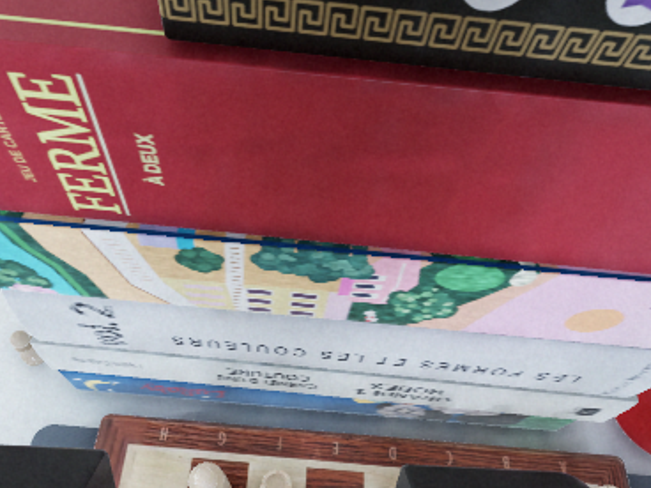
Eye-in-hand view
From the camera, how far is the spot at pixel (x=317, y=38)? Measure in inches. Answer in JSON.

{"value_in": 4.7}

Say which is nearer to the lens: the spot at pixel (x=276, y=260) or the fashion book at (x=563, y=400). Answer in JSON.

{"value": "spot at pixel (x=276, y=260)"}

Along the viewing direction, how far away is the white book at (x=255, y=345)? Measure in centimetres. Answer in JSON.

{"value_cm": 22.7}

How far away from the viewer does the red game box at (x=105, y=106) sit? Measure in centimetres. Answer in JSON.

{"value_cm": 12.9}

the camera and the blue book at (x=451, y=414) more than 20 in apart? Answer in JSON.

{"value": false}

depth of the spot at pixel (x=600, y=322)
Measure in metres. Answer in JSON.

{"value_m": 0.203}

